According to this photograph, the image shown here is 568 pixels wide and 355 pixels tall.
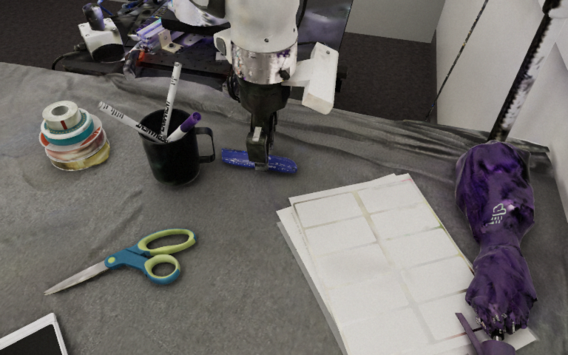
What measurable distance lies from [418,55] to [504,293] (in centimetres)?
208.8

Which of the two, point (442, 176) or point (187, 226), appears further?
point (442, 176)

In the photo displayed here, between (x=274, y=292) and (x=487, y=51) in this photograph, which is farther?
(x=487, y=51)

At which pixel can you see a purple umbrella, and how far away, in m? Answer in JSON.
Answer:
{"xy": [505, 171], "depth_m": 0.595}

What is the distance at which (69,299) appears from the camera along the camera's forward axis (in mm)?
528

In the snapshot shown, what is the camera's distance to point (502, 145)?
0.609 metres

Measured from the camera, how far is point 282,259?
574 mm

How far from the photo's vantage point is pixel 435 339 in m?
0.497

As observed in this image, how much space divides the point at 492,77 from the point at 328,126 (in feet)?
2.167

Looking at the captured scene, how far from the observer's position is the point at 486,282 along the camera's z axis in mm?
508

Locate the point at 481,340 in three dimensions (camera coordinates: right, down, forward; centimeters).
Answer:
(24.5, 20.2, 50.0)

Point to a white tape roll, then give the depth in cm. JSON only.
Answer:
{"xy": [61, 112], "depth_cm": 67.0}

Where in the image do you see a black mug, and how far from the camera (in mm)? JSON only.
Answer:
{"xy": [175, 164], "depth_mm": 614}

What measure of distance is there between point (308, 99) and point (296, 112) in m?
0.265

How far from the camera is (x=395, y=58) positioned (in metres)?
2.307

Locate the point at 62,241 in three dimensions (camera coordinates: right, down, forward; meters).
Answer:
(-0.322, 0.093, 0.587)

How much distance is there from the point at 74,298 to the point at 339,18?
903 millimetres

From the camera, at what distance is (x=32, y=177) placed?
2.197 feet

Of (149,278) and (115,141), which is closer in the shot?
(149,278)

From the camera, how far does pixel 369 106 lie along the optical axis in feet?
6.542
